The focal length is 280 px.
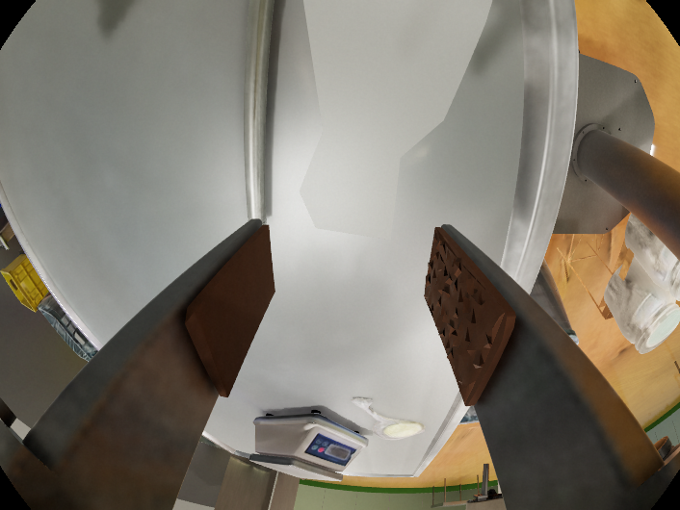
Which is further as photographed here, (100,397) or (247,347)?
(247,347)

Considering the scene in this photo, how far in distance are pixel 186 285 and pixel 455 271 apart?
0.058 m

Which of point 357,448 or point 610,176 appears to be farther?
point 357,448

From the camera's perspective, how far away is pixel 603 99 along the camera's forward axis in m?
0.430

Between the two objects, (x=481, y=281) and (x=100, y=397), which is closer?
(x=100, y=397)

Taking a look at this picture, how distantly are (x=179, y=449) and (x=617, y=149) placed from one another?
834mm

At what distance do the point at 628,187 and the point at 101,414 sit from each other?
770 millimetres

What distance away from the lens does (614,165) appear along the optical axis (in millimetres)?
393

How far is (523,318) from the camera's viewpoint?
0.037m

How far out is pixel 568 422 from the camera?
0.070ft

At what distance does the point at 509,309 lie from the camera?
4.0cm

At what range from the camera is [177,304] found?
0.131 feet

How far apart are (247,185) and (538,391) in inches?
10.00

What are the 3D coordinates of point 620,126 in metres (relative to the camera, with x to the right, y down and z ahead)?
(0.848, -0.393, 0.451)

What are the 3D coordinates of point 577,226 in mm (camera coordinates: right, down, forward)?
(797, -98, 680)

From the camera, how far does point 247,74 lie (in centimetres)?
17.6

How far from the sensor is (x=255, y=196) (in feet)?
0.805
